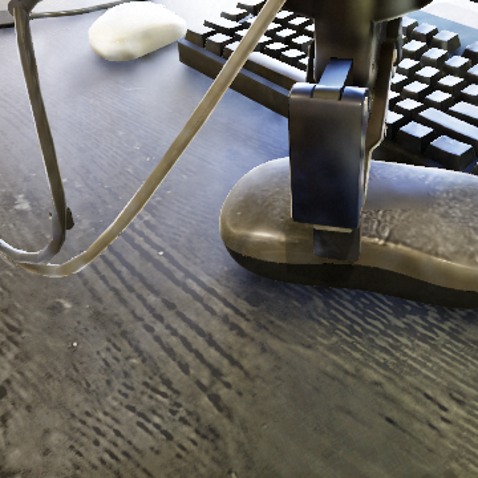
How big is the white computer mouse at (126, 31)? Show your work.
Physical size ~ 8.6 cm
Edges: (90, 47), (173, 11)
Size in pixels = sqrt((173 - 90)**2 + (47 - 11)**2) = 90 px
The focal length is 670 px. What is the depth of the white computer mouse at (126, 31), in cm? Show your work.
Distance = focal length * physical size / size in pixels = 670 * 8.6 / 90 = 64.0 cm
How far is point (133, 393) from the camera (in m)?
0.328
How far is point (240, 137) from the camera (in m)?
0.495
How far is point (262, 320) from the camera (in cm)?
35.8
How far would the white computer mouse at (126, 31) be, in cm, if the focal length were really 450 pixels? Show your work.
Distance = focal length * physical size / size in pixels = 450 * 8.6 / 90 = 43.0 cm
